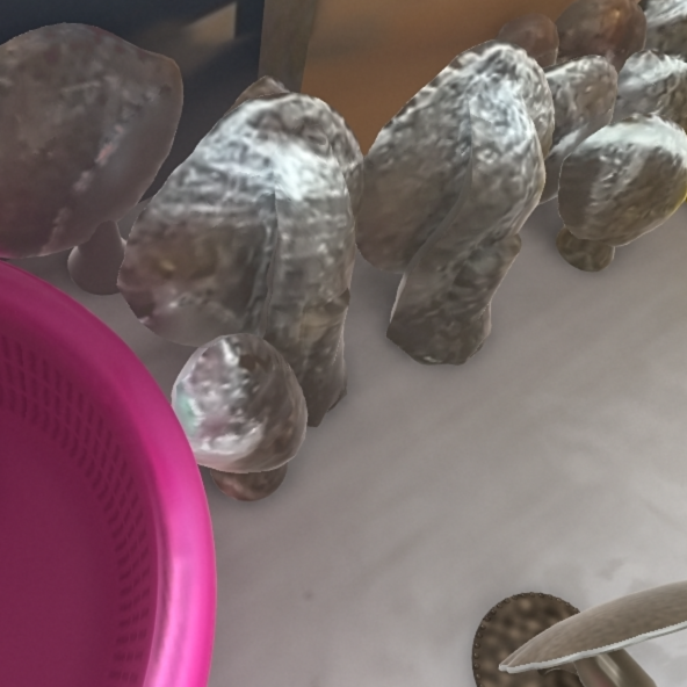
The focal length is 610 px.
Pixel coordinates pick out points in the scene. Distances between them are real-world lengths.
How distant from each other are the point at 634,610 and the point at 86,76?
1.003ft

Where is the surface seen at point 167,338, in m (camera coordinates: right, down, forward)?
(-0.084, -0.002, 0.285)

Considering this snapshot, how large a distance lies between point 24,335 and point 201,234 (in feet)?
0.295

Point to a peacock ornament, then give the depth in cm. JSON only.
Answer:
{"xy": [529, 682], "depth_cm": 28.7}

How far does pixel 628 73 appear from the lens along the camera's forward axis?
41.8 cm

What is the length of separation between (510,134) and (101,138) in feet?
0.628

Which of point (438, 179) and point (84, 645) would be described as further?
point (438, 179)

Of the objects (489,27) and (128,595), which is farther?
(489,27)

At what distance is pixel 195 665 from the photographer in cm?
19.3

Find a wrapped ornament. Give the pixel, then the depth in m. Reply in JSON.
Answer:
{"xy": [290, 277], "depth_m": 0.266}

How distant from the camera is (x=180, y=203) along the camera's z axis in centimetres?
24.1

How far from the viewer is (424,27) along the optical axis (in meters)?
0.374

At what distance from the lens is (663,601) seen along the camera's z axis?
208 mm

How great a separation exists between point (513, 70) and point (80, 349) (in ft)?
0.771

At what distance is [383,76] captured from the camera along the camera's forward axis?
39.4cm

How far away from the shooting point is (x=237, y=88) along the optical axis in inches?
15.37

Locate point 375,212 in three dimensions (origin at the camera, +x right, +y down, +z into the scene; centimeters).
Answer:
(1.6, -6.7, 31.9)

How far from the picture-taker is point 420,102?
29.1 cm

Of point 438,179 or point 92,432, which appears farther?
point 438,179
